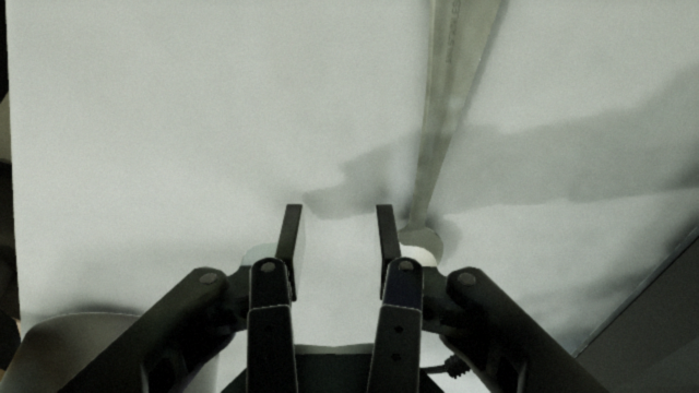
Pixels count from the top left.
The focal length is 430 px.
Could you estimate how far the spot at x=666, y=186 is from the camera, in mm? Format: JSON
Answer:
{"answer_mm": 180}
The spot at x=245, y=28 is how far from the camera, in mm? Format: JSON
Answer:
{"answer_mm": 121}
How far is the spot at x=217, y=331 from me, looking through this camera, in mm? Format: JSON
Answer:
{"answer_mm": 142}
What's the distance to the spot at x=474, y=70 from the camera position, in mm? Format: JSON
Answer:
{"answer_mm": 128}
